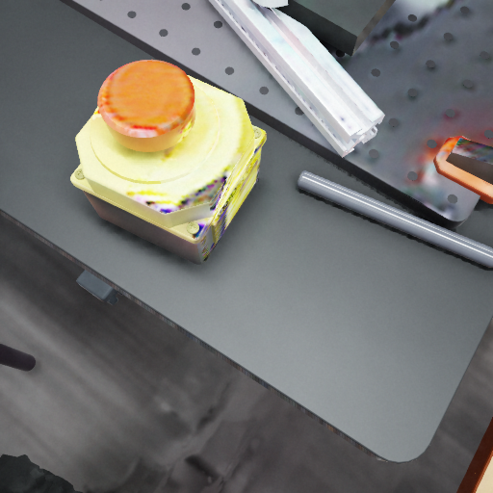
- the stop button located at (x=171, y=174) width (real) (m): 0.09
- the stop button located at (x=171, y=174) depth estimate (m): 0.24
- spatial distance the pen located at (x=449, y=239) to the stop button located at (x=171, y=174) (m): 0.16
